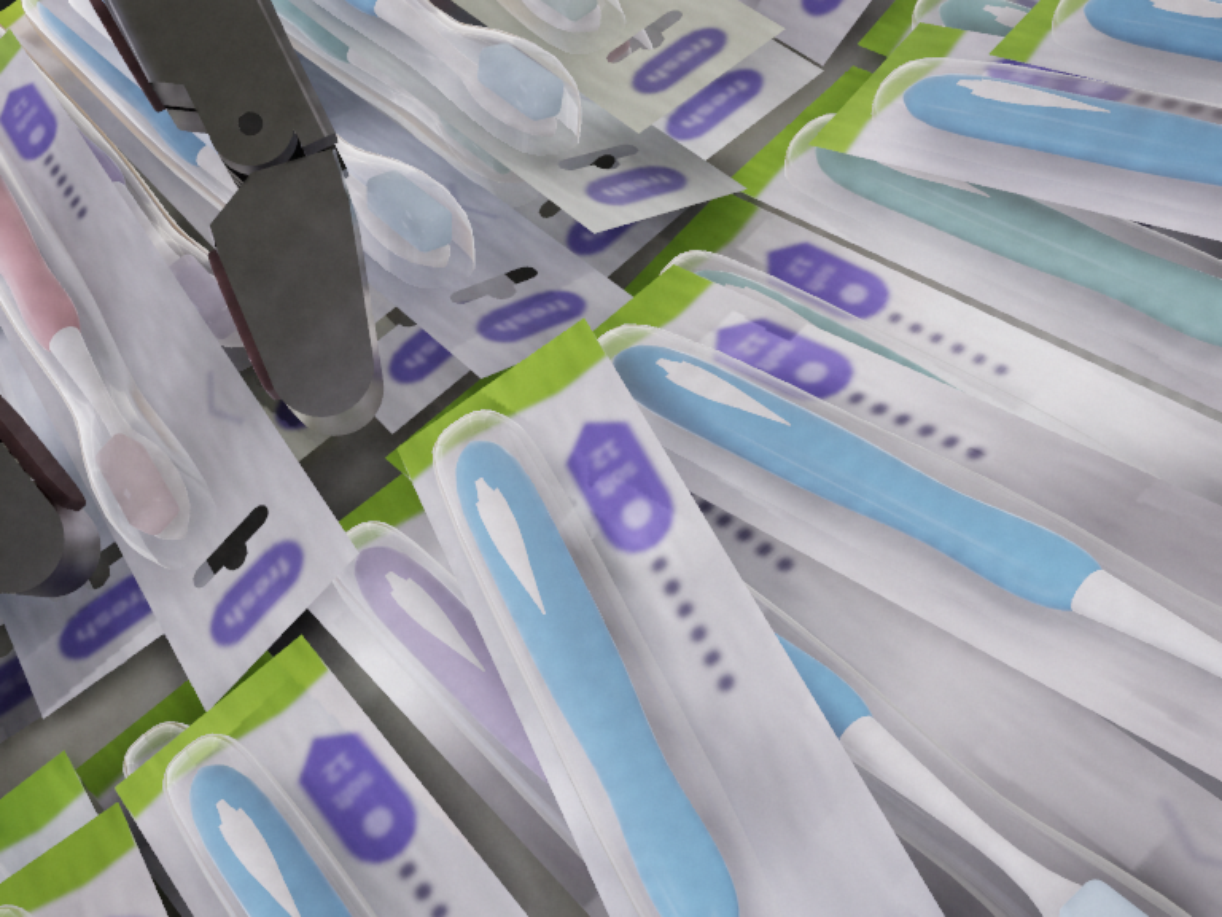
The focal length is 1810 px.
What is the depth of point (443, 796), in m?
0.343
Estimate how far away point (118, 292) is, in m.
0.434
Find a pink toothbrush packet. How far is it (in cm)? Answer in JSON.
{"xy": [104, 397], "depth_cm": 40.2}
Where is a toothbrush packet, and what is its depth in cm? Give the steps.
Position in the image: (537, 475)
Opposite edges: (536, 754), (763, 617)
Size in the image = √((763 - 536)² + (754 - 617)²) = 265 px
Real size ≈ 4.6 cm
Distance = focal length · real size / size in the image = 1810 · 4.6 / 265 = 31.4 cm
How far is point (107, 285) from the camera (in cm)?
43.7
